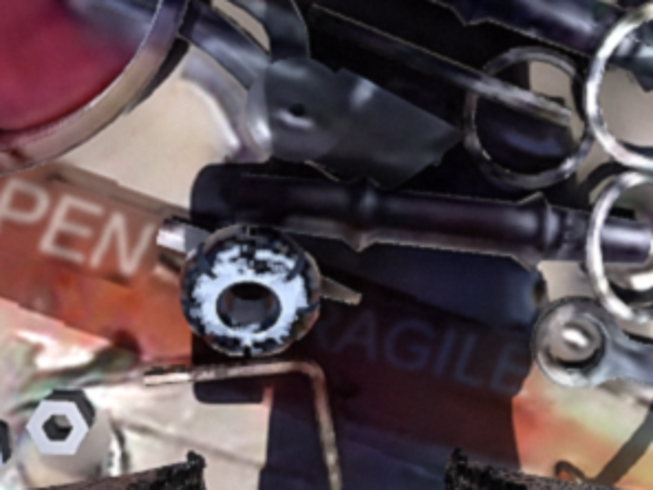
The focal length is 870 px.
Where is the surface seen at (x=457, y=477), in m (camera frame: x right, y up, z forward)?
(0.026, -0.046, 0.171)

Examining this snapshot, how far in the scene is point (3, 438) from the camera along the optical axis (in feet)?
0.850

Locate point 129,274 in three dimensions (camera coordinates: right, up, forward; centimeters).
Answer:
(-5.9, -0.9, 25.9)

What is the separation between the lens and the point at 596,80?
0.778 ft

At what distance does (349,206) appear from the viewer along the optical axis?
0.239 meters

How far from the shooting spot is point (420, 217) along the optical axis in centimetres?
24.0

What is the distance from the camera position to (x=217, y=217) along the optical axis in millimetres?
258

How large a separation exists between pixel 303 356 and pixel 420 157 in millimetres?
69

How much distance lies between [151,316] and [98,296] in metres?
0.017

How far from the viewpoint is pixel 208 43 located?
0.242 m

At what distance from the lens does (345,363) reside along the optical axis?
263 millimetres

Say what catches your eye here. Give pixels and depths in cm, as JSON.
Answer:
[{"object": "pliers", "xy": [358, 126], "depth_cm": 24.5}, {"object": "dark collared rod", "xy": [431, 224], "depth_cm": 24.1}, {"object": "notched metal ring", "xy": [215, 305], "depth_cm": 23.7}]

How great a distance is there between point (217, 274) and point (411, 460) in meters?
0.088

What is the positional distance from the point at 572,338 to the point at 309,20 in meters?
0.123

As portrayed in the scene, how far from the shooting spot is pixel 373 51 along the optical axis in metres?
0.249
